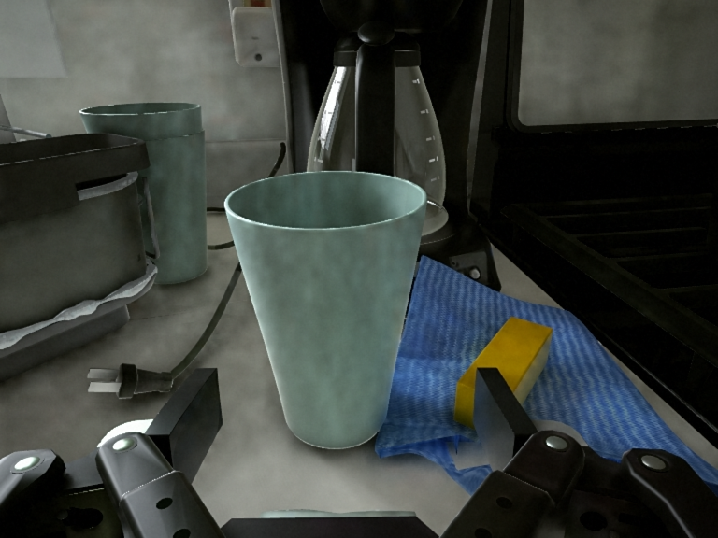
(1) Give me the range from the camera to the cup near x=325, y=300. Report lengths in inches.
Solution: around 6.8 in
(2) Give me the range from the camera to the unplugged power cable near x=136, y=377. Report lengths in inches.
Solution: around 9.9 in
(3) Give me the range from the camera to the grate near x=681, y=209. Report lengths in inches.
Solution: around 18.0 in
